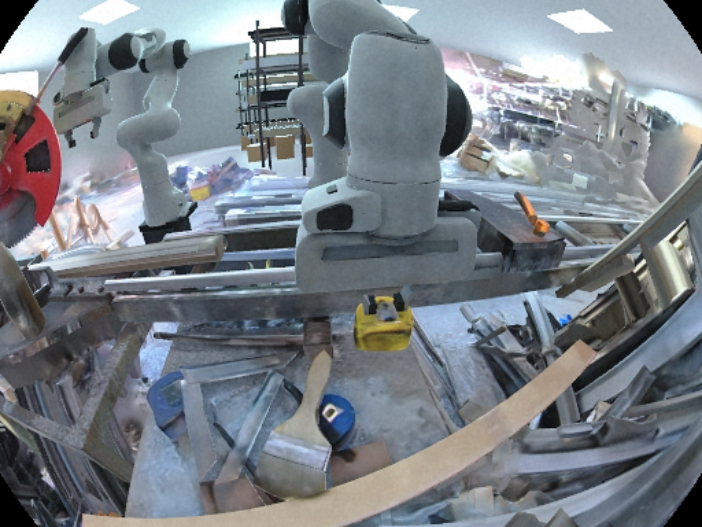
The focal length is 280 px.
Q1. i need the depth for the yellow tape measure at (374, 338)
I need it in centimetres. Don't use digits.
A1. Thirty centimetres.

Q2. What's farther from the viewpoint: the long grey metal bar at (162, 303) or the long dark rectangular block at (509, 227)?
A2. The long dark rectangular block.

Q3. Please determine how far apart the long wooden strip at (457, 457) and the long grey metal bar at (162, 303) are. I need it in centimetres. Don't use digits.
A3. Forty-five centimetres.

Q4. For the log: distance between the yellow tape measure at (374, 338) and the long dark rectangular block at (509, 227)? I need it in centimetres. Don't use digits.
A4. Thirty-one centimetres.

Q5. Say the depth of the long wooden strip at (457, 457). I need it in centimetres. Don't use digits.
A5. Twenty-three centimetres.

